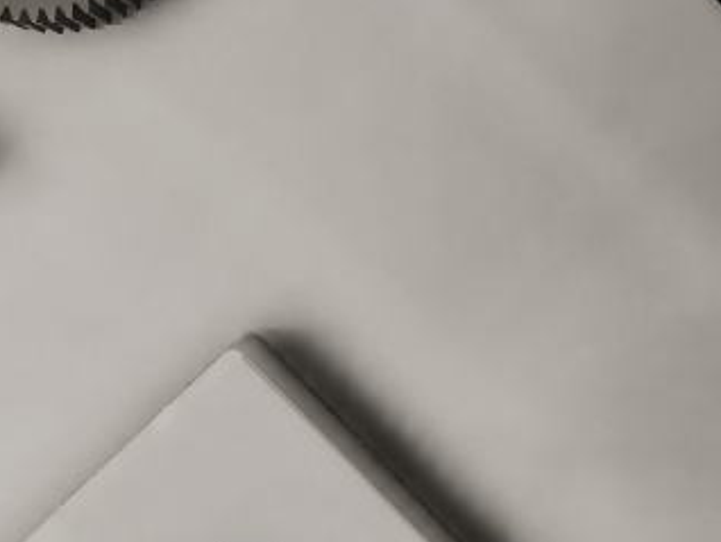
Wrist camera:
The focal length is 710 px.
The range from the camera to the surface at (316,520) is 13.9 cm.
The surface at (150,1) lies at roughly 14.5 cm from the camera.
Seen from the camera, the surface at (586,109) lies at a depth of 14.0 cm.
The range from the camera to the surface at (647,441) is 14.6 cm.
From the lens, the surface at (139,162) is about 14.9 cm away.
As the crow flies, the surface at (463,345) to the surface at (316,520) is 4.7 cm.
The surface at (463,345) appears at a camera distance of 14.7 cm.
